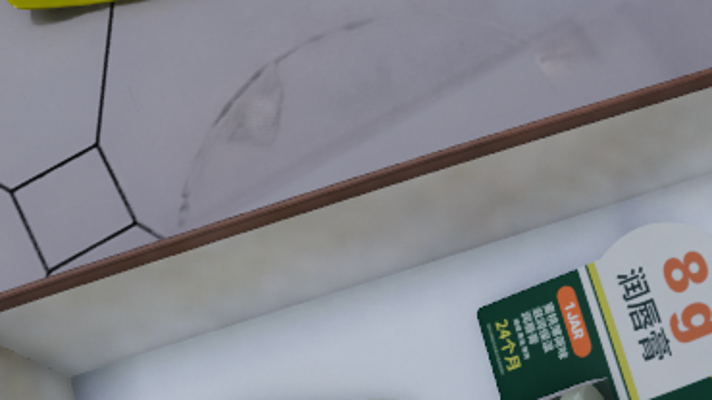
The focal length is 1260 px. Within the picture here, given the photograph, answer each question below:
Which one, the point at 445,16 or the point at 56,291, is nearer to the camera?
the point at 56,291

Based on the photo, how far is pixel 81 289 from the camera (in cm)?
45.7

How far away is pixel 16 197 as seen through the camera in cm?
59.0

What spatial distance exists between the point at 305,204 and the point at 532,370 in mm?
136

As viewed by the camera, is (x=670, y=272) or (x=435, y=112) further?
(x=435, y=112)

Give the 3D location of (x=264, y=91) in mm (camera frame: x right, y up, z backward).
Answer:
(-42, 51, -589)

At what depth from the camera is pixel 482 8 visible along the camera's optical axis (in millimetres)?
586

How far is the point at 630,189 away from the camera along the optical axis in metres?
0.527

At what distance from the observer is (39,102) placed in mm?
604

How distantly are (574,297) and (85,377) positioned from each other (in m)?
0.212

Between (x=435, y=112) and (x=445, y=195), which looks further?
(x=435, y=112)

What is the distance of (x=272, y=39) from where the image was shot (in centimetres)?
59.7

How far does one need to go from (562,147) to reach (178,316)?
0.172 m

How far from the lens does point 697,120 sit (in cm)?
46.9

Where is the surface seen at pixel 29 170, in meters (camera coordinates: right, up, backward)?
(-0.151, 0.014, -0.593)

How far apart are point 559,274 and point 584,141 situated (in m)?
0.095

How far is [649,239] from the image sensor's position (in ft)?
1.639

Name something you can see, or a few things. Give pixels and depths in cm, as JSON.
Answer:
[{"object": "lip balm package", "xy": [661, 302], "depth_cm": 49.4}]
